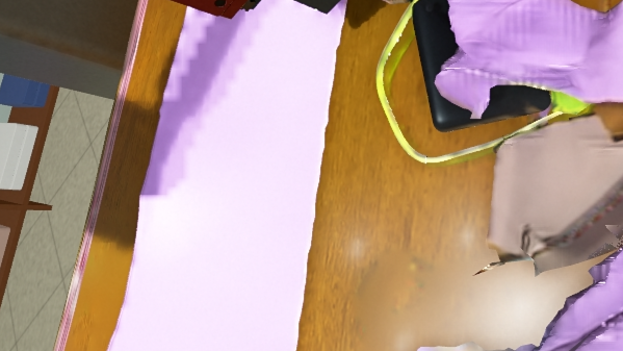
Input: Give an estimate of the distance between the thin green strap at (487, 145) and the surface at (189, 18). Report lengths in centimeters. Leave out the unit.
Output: 29.3
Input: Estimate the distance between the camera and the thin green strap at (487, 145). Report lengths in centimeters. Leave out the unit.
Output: 21.0
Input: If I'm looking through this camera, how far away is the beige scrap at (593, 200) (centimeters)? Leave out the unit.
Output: 18.0
